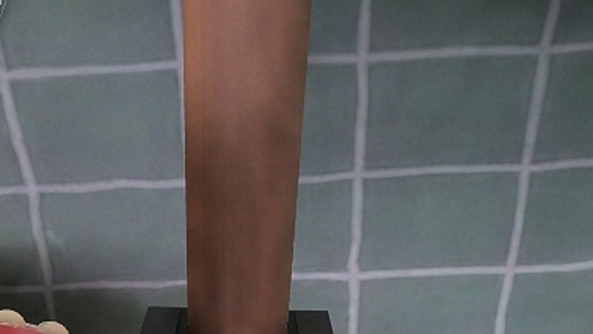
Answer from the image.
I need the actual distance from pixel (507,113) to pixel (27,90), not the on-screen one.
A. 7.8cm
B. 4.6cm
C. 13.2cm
C

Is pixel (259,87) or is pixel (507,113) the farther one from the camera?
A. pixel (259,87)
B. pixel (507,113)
B

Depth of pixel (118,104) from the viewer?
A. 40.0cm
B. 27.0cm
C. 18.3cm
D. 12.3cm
B

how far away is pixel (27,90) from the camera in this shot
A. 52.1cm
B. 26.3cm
B

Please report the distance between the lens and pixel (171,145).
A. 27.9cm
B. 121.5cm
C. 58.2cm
A

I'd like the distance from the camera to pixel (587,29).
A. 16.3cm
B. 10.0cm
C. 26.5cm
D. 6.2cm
C

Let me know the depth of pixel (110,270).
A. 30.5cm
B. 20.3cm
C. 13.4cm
A

